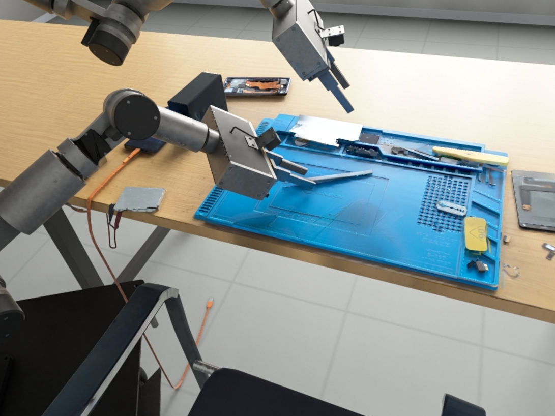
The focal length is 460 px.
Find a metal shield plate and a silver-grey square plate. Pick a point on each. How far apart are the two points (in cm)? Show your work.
Metal shield plate: pixel (323, 126), depth ≈ 87.7 cm
Silver-grey square plate: pixel (141, 203), depth ≈ 78.0 cm
Gap across the image ≈ 35.4 cm
Depth gap = 87.7 − 78.0 = 9.7 cm
Distance = √(gap across the image² + depth gap²) = √(35.4² + 9.7²) = 36.7 cm
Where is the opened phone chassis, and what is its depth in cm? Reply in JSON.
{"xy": [253, 87], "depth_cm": 103.7}
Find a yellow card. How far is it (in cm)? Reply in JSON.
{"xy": [473, 227], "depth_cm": 66.8}
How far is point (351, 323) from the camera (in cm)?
142.2
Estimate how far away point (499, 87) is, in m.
0.947
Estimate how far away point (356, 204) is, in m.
0.734
